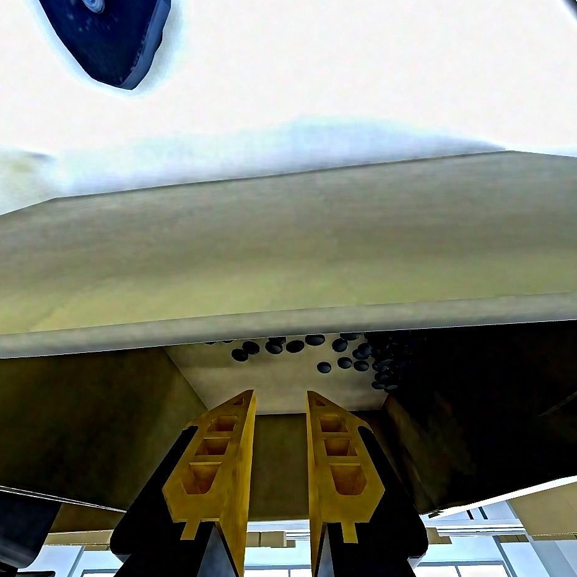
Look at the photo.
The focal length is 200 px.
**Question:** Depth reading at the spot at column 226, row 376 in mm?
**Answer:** 161 mm

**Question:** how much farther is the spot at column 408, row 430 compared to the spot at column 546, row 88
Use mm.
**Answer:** 95 mm

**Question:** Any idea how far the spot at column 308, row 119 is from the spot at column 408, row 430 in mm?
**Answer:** 201 mm

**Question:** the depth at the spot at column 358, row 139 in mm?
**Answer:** 67 mm

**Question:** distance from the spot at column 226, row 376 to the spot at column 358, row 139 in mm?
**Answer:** 167 mm

